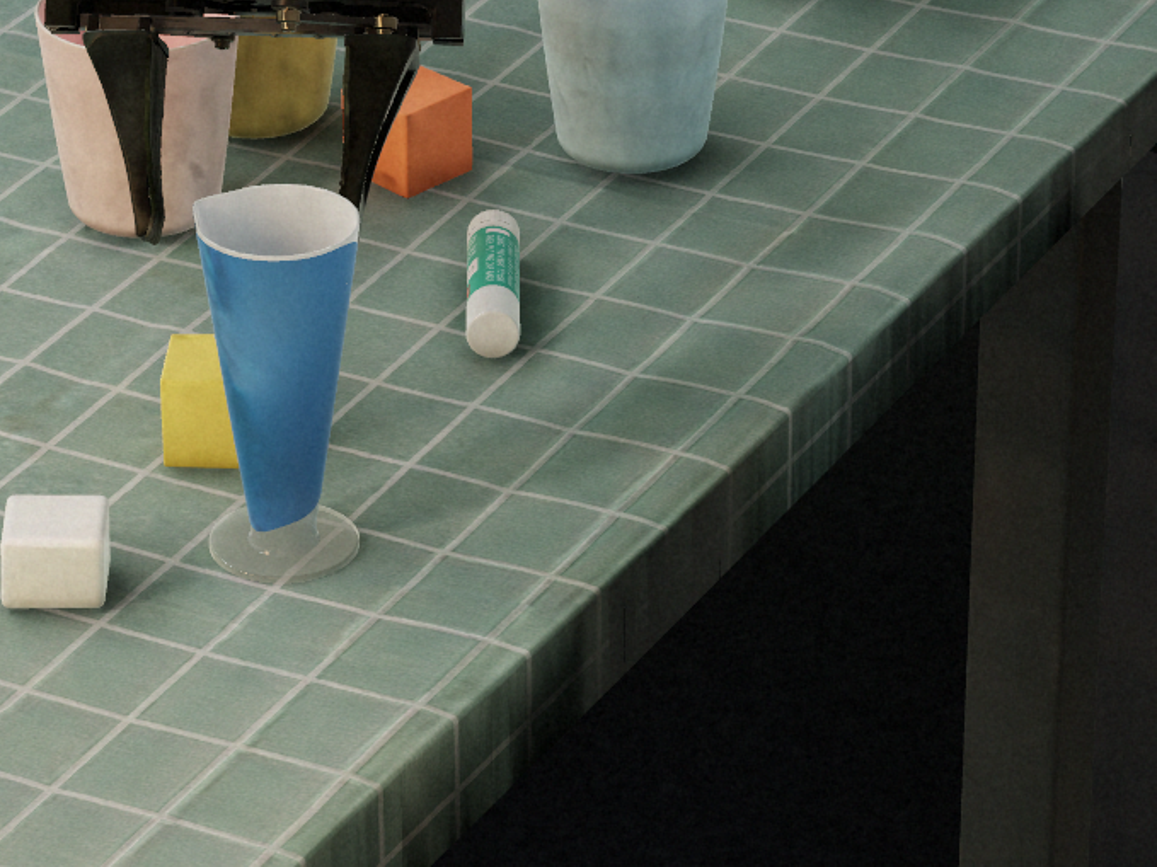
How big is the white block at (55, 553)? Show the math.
Physical span ≈ 3.9 cm
Edges: (55, 495), (55, 607)
Span in pixels = 607 - 495 = 112 px
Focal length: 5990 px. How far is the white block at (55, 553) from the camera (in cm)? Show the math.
Distance = focal length · physical span / span in pixels = 5990 · 3.9 / 112 = 208.6 cm
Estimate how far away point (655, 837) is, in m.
3.230
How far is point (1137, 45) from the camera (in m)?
2.349
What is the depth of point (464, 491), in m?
2.049
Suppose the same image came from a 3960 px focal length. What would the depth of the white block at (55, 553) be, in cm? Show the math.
Distance = focal length · physical span / span in pixels = 3960 · 3.9 / 112 = 137.9 cm
